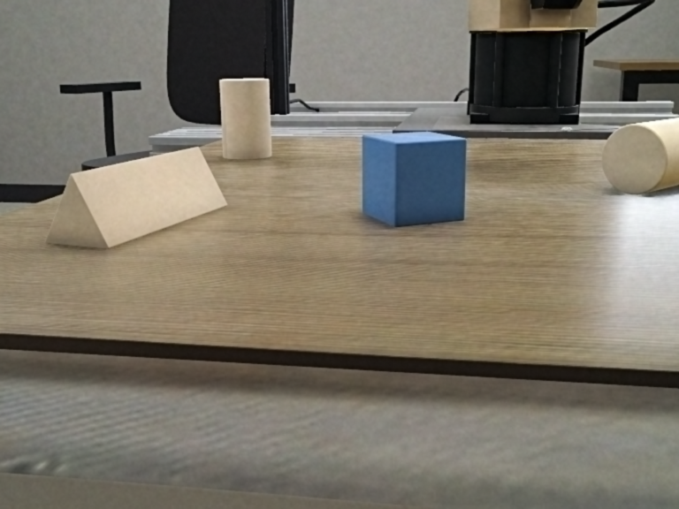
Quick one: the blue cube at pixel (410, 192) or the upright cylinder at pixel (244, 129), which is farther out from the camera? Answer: the upright cylinder
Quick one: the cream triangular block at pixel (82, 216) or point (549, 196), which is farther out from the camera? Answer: point (549, 196)
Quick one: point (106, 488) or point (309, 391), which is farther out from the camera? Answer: point (309, 391)
